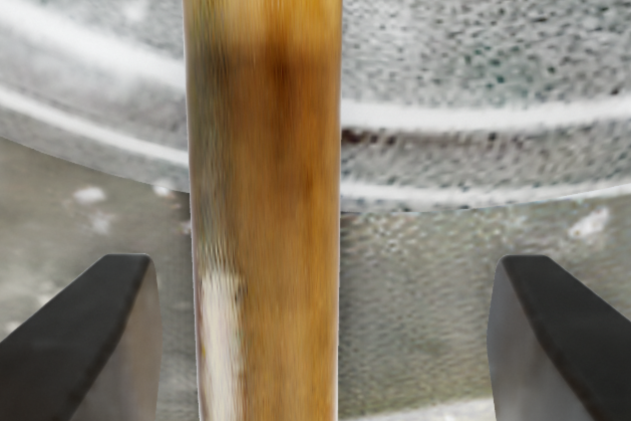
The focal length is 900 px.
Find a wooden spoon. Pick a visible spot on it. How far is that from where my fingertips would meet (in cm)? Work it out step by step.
Where the fingertips would meet: pixel (324, 303), depth ≈ 8.1 cm
Wooden spoon: pixel (251, 343), depth ≈ 8.6 cm
Ahead = object depth - fingertip depth = 8.6 - 8.1 = 0.5 cm
Right of the fingertips ≈ -0.7 cm
Down from the fingertips ≈ 0.4 cm
Distance = √(ahead² + right² + down²) = √(0.5² + (-0.7)² + 0.4²) = 0.9 cm
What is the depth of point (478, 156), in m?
0.089
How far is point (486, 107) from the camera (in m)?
0.089
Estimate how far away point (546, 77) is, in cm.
8.9
